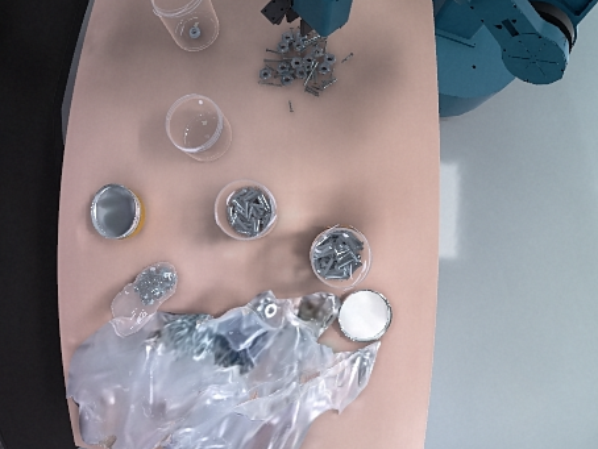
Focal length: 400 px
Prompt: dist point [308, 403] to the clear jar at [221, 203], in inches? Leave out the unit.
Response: 12.6

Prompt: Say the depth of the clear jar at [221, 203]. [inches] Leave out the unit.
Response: 22.4

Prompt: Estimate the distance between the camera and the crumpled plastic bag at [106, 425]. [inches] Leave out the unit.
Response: 23.2

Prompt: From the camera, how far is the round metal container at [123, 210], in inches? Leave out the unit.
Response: 23.1

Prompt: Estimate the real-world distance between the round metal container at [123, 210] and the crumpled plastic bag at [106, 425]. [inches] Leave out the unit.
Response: 15.1

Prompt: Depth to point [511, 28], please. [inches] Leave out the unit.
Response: 12.7

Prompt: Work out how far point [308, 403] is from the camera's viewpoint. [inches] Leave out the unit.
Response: 21.6

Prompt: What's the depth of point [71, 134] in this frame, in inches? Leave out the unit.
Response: 24.3

